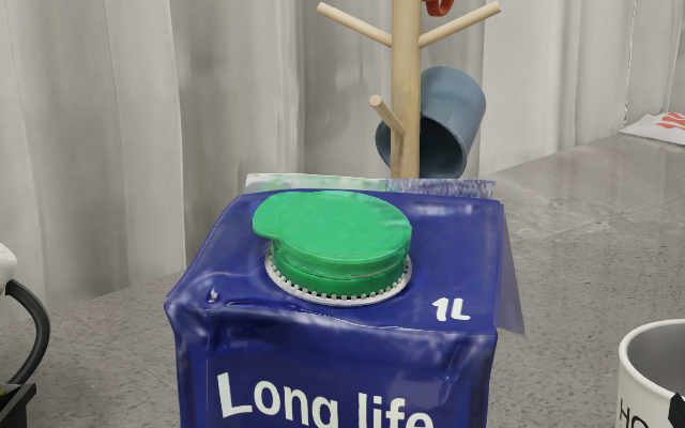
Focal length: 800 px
the white cup seen at <36, 355> left-right relation to gripper	left
closest to claw, the point at <669, 334> or the point at <474, 290>	the point at <474, 290>
the point at <209, 248> L/R of the gripper	left
jaw tips to the point at <209, 248> forward along the gripper's axis	0.07 metres
TCP to the white cup seen at <36, 355> along tool axis	0.25 metres
